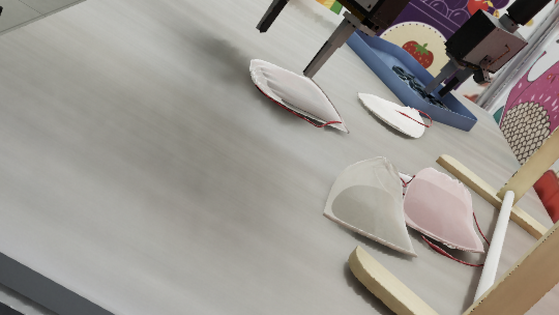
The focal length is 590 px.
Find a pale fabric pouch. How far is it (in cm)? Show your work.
Location: (289, 88)
Edges: (249, 66), (342, 118)
Apparent size = sqrt((342 - 249)^2 + (118 - 66)^2) = 107 px
Real size ≈ 13.8 cm
Distance = focal length * real size / apparent size = 590 * 13.8 / 107 = 76.1 cm
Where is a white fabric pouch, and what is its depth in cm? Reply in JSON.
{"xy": [394, 112], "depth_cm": 89.5}
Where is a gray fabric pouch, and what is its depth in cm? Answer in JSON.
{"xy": [379, 205], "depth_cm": 57.4}
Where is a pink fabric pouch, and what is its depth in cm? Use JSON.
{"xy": [445, 203], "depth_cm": 65.5}
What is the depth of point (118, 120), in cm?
48.0
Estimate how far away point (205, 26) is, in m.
0.78
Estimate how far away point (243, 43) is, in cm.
81.0
